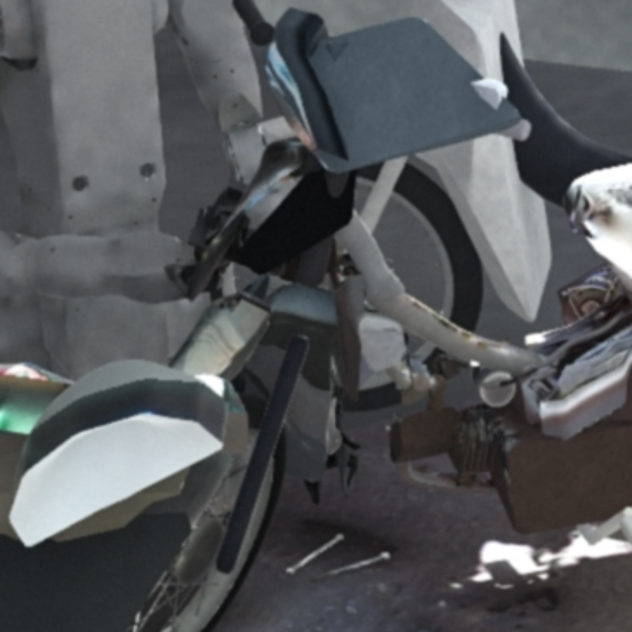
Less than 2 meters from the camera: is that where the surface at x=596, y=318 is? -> no
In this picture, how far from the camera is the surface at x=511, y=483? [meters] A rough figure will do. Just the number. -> 4.5
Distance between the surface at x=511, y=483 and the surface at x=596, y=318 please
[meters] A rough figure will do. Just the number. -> 0.3
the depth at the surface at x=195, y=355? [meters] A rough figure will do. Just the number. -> 4.2
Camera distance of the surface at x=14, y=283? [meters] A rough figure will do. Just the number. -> 4.7
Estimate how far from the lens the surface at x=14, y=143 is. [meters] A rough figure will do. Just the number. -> 4.9
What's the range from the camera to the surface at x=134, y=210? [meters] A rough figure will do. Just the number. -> 4.8
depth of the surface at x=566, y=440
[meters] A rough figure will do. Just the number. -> 4.5
